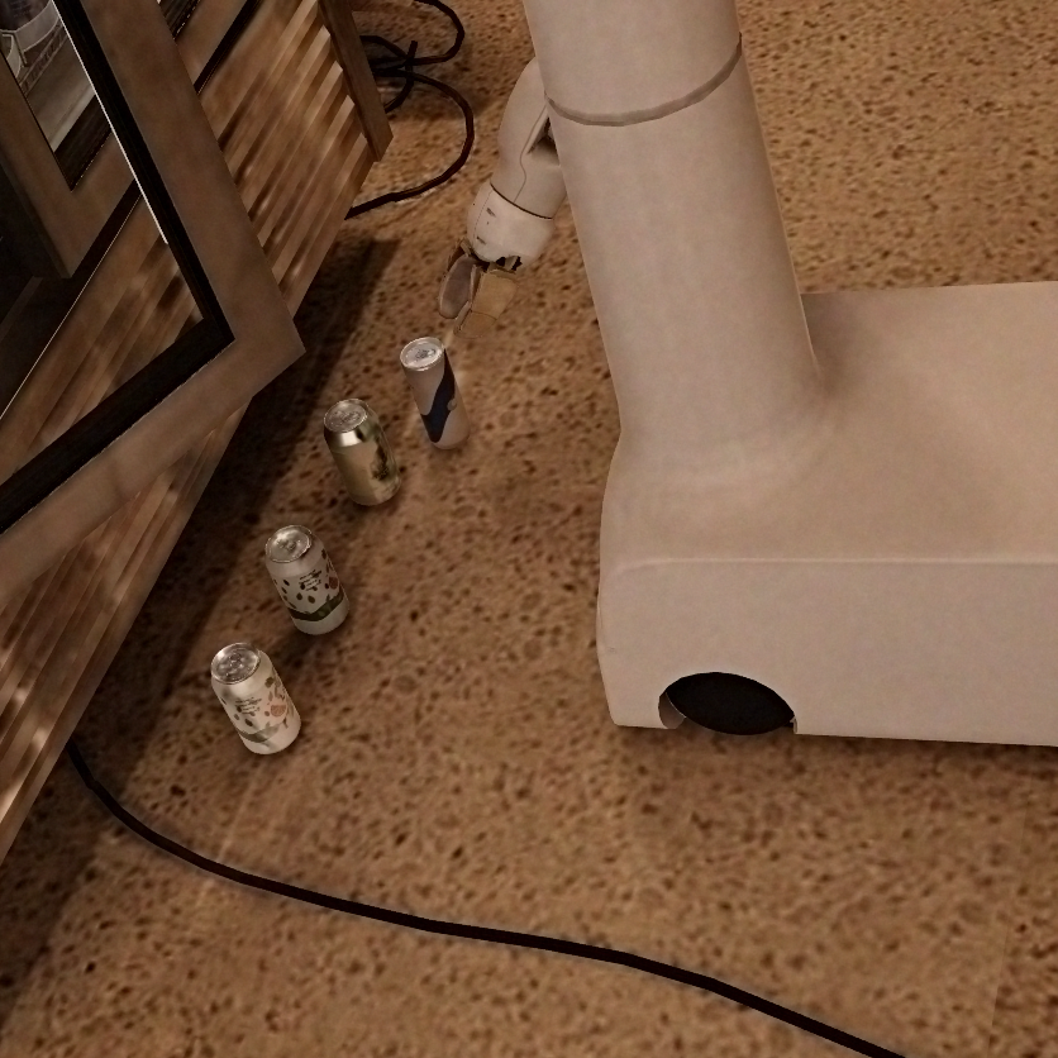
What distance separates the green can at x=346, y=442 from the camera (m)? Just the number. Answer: 2.1
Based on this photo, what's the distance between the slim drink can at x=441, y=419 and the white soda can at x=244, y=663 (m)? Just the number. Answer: 0.4
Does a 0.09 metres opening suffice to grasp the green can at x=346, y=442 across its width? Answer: Yes.
